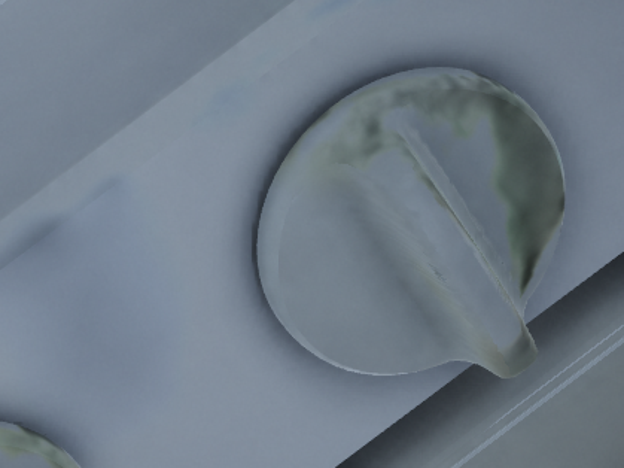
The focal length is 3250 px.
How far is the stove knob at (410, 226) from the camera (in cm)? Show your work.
Real size ~ 5.3 cm
Opposite edges: (381, 375), (441, 67)
Apparent size = sqrt((441 - 381)**2 + (375 - 67)**2) = 314 px
Distance from the camera = focal length * real size / apparent size = 3250 * 5.3 / 314 = 54.9 cm
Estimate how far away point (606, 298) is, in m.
0.556
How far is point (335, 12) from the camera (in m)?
0.504
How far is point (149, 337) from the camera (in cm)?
51.5
